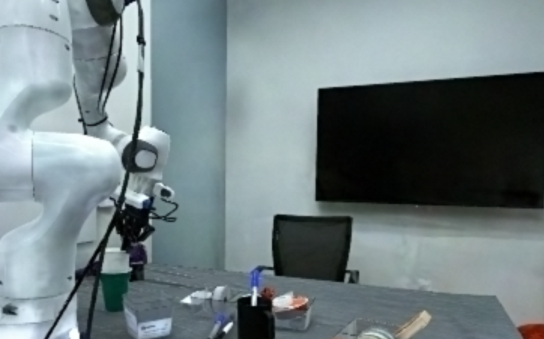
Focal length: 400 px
Estimate depth: the spot at x=132, y=149. (in millimetres)
Answer: About 533 mm from the camera.
Looking at this photo, is the spot at x=35, y=290 or the spot at x=116, y=293 farther from where the picture was taken?
Answer: I'd go with the spot at x=116, y=293.
Find the real distance, not the image one, between the spot at x=224, y=195 and the spot at x=35, y=290. (in millimetres)
Answer: It's about 2503 mm.
Tell me which of the spot at x=224, y=195 and the spot at x=90, y=185 sits nearer to the lens.
Answer: The nearer one is the spot at x=90, y=185.
depth from camera for the spot at x=433, y=180
(in millimetres)
Answer: Its depth is about 2470 mm.
